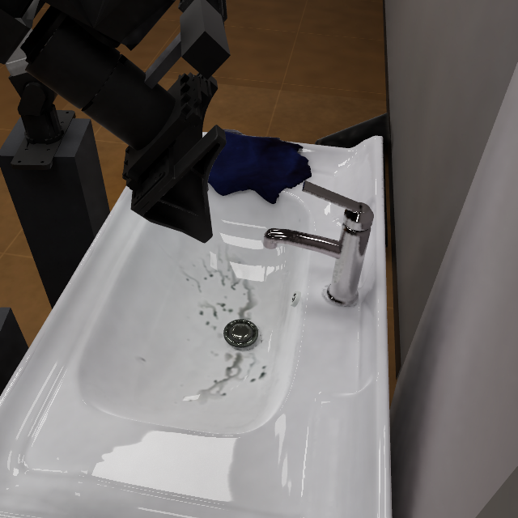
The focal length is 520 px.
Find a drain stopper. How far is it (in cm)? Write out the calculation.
Pixel: (235, 331)
Edge pixels: (230, 332), (251, 332)
Size in the image = 251 − 230 = 21 px
Physical size ≈ 3.4 cm
Depth = focal length × physical size ÷ size in the image = 520 × 3.4 ÷ 21 = 84.2 cm
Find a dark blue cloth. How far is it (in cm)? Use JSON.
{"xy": [268, 165], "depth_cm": 99.7}
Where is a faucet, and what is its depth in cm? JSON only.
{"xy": [343, 283], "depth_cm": 73.5}
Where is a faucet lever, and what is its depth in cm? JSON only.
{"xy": [359, 218], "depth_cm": 65.8}
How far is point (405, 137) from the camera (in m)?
2.02
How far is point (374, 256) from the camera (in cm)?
76.0
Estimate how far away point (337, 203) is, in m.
0.66
